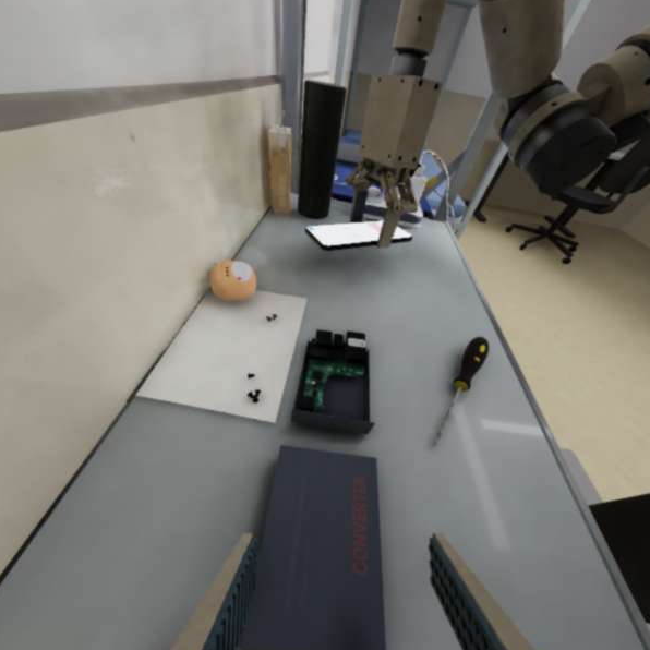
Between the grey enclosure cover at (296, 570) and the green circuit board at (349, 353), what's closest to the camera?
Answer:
the grey enclosure cover
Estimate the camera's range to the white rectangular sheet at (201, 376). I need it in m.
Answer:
approximately 0.242 meters
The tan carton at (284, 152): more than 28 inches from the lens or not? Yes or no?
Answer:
no
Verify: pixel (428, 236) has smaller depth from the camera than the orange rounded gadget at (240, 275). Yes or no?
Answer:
no
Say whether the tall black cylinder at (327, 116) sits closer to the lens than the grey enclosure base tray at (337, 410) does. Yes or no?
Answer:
no
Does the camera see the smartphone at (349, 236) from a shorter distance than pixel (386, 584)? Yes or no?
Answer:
no
